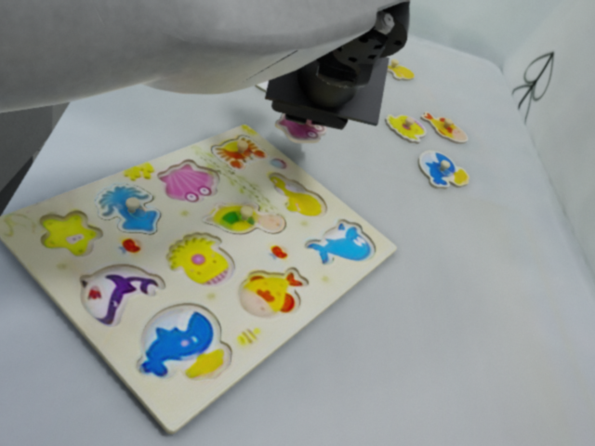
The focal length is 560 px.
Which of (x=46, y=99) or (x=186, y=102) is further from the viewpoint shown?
(x=186, y=102)

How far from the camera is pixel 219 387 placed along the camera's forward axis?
39.7cm

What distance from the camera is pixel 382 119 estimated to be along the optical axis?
74.1 cm

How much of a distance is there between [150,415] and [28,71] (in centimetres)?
24.3

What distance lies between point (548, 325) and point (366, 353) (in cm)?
21.4

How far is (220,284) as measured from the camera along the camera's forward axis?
460 mm

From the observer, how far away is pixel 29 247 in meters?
0.422

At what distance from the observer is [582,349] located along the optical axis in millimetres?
555

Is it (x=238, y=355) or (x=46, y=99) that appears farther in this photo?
(x=238, y=355)

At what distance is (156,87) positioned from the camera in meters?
0.320

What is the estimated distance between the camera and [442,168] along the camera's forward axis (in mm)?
690

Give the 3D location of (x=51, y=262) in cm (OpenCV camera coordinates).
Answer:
(-18.7, 3.0, 42.0)

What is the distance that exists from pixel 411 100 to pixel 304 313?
0.445 metres

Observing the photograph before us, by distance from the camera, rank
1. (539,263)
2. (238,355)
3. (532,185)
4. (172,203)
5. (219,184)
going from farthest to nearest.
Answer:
(532,185) → (539,263) → (219,184) → (172,203) → (238,355)

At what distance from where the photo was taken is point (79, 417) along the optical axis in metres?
0.360

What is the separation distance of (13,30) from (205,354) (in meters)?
0.269

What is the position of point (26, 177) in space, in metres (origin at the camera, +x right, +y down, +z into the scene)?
(-0.237, -0.039, 0.483)

